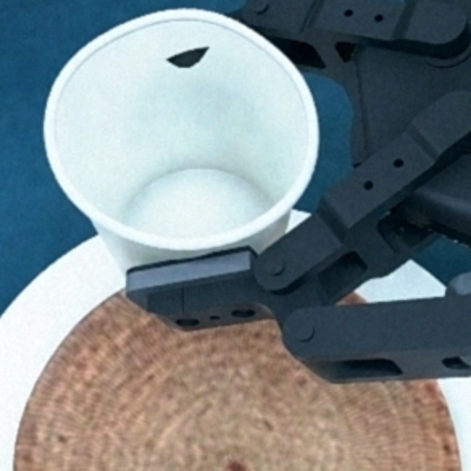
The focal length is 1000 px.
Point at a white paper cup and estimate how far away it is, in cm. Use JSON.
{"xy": [110, 155], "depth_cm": 31.3}
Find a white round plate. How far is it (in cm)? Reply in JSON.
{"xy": [10, 363], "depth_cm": 36.8}
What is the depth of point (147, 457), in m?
0.347
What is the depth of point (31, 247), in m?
0.469
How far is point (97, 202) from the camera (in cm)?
30.9
